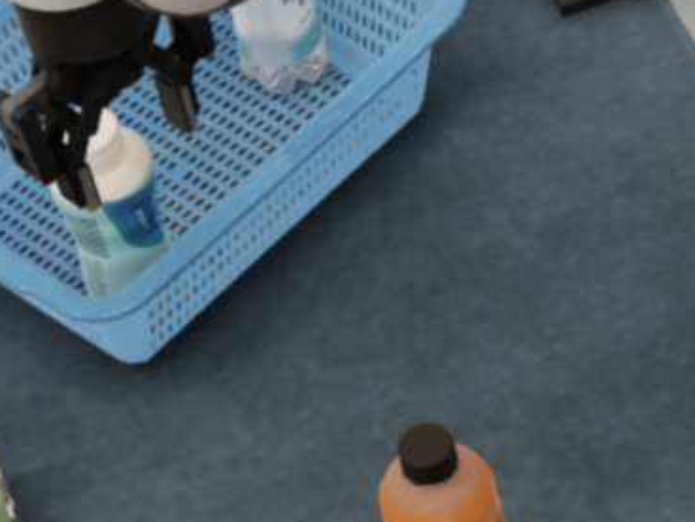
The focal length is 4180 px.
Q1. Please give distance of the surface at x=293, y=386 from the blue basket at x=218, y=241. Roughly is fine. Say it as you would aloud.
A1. Thirteen centimetres

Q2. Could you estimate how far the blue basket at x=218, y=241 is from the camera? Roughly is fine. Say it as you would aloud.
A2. Two hundred sixty-four centimetres

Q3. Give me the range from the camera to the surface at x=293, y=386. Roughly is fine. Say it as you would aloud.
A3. Two hundred fifty-five centimetres

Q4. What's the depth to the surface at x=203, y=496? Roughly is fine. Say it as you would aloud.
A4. Two hundred fifty-one centimetres

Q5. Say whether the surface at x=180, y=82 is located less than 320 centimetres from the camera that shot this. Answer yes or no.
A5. Yes

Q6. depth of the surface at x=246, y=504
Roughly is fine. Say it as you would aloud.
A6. Two hundred fifty centimetres

